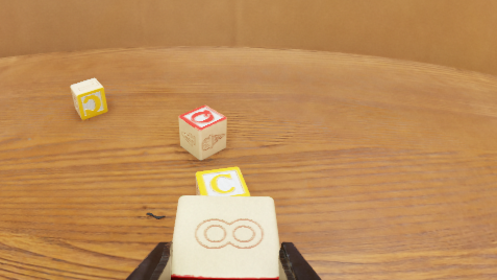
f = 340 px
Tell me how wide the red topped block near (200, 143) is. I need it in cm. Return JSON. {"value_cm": 4.0}
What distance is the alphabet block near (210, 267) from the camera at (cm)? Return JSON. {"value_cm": 8.2}
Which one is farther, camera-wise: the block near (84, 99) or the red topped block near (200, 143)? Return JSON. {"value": "block"}
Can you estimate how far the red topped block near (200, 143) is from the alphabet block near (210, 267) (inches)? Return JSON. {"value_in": 7.3}
